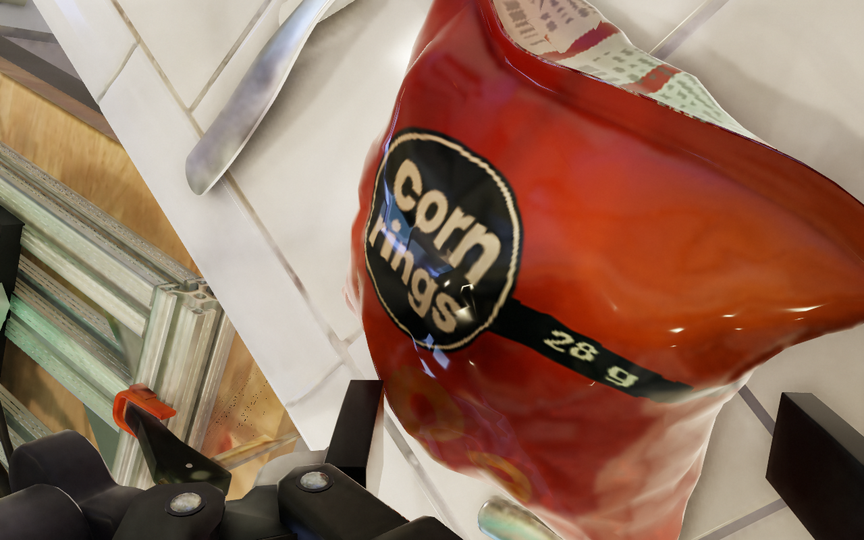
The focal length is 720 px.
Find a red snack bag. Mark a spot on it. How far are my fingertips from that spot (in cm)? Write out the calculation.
Where the fingertips would meet: pixel (568, 397), depth ≈ 17.0 cm
Red snack bag: pixel (617, 234), depth ≈ 12.7 cm
Ahead = object depth − fingertip depth = 12.7 − 17.0 = -4.3 cm
Right of the fingertips ≈ 0.0 cm
Down from the fingertips ≈ -3.6 cm
Straight-line distance = √(ahead² + right² + down²) = √((-4.3)² + 0.0² + (-3.6)²) = 5.6 cm
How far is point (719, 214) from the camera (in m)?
0.12
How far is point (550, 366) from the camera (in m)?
0.13
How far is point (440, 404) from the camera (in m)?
0.15
